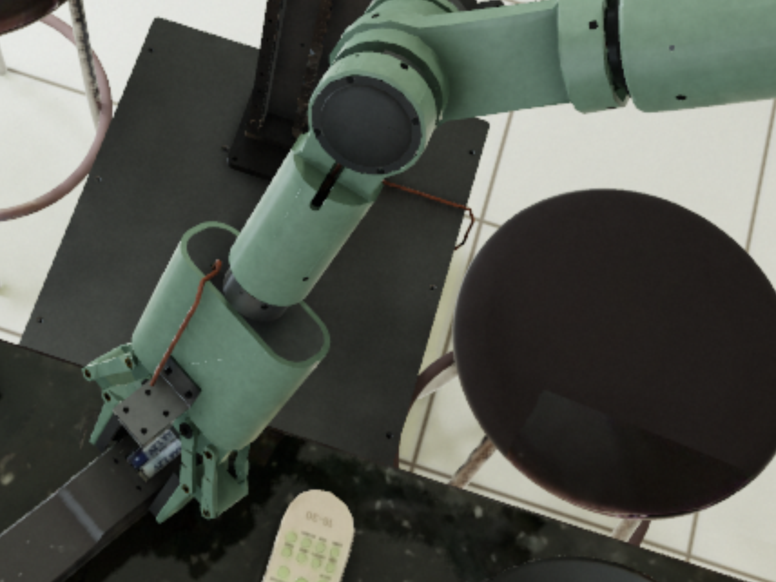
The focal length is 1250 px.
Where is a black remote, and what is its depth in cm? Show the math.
Pixel: (20, 548)
Edges: (48, 496), (96, 554)
Span in pixels = sqrt((96 - 48)**2 + (554 - 496)**2) = 75 px
True span ~ 4.7 cm
Distance = focal length * true span / span in pixels = 1250 * 4.7 / 75 = 78.3 cm
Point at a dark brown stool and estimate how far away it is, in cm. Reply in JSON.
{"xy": [651, 345], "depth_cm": 138.6}
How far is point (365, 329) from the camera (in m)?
1.734
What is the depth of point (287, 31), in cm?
158.9
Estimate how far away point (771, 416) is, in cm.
136.9
